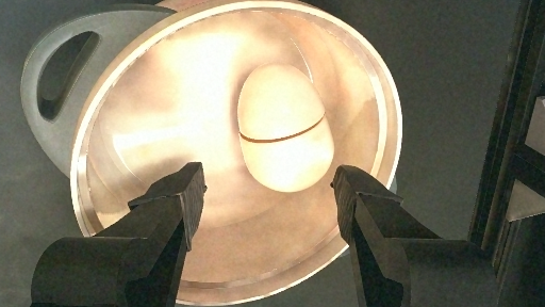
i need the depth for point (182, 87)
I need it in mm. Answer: 206
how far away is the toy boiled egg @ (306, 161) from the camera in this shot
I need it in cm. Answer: 19.7
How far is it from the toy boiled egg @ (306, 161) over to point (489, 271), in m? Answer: 0.095
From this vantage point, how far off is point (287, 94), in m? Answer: 0.190
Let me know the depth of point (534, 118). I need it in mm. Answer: 258
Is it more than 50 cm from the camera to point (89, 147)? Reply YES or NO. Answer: NO
